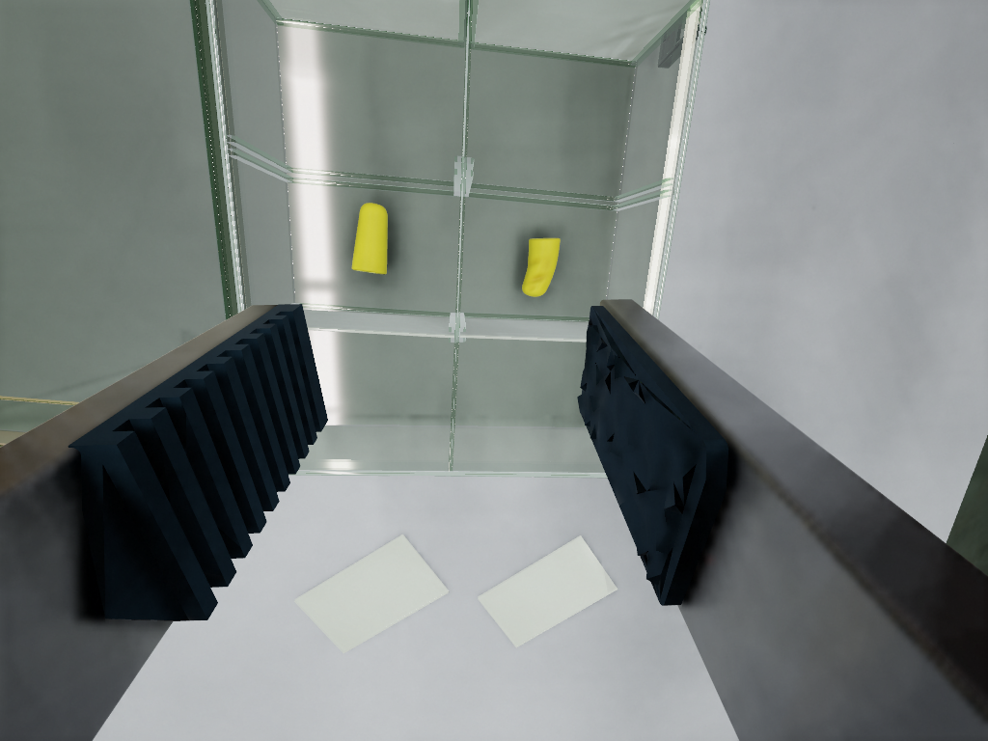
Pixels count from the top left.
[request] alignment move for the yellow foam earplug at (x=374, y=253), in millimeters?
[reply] left 32, then up 6
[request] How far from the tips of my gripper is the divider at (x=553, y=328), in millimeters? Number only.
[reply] 81
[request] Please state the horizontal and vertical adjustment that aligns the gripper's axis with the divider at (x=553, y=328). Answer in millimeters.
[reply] right 33, then down 20
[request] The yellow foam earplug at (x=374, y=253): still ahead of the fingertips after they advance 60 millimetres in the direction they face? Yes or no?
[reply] yes
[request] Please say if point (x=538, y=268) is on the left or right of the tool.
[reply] right
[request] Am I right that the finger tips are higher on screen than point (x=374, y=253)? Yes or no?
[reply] no
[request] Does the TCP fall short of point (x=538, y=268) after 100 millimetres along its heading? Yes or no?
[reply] no
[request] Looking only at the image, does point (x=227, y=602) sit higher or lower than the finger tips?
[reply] lower
